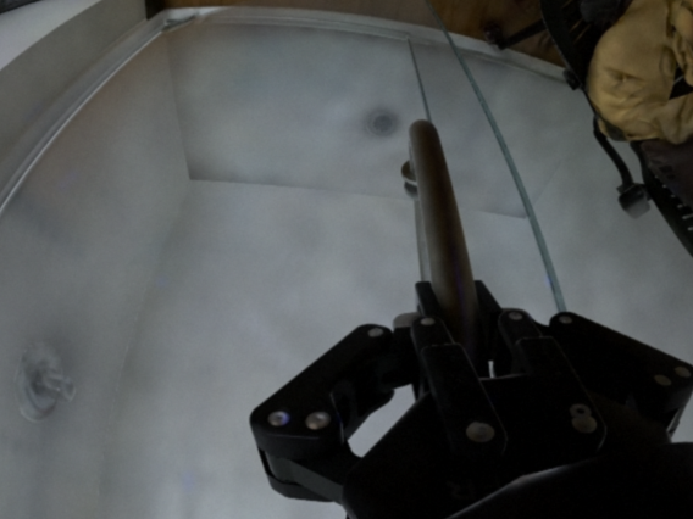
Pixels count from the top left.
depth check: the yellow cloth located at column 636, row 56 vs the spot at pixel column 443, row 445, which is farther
yellow cloth located at column 636, row 56
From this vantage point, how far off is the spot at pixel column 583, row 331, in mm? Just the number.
106
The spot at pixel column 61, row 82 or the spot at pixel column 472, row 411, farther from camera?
spot at pixel column 61, row 82
